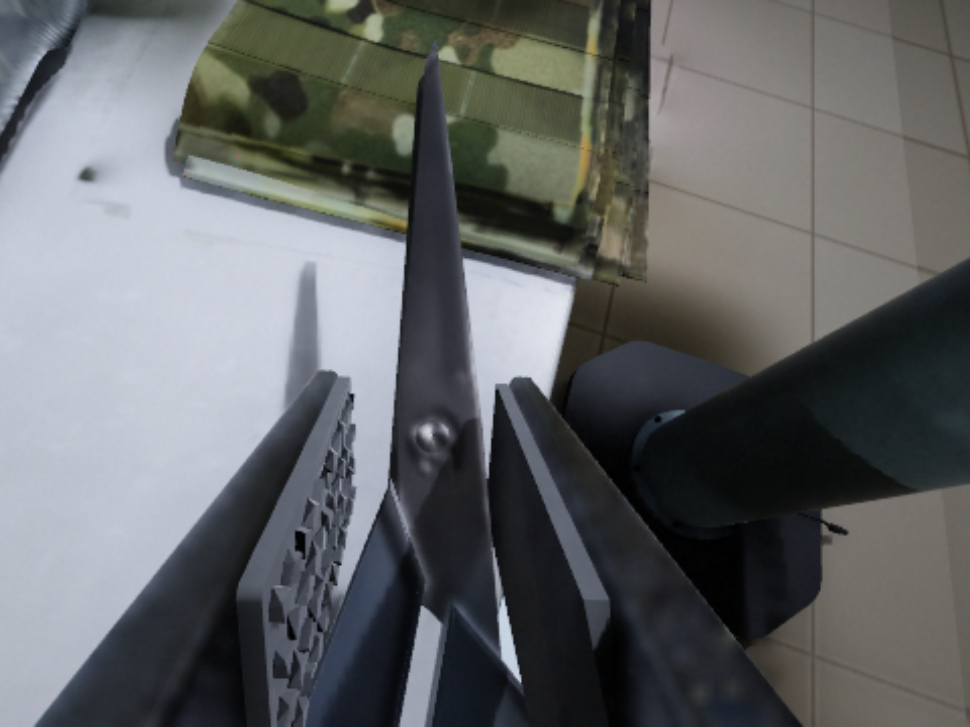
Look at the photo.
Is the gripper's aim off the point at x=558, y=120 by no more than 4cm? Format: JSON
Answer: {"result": false}
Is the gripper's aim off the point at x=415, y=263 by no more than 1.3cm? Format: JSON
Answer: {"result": false}
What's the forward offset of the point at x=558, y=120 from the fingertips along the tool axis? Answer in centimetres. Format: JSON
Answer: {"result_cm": 10.0}
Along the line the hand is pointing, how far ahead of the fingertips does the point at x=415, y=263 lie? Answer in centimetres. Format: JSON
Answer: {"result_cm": 2.0}
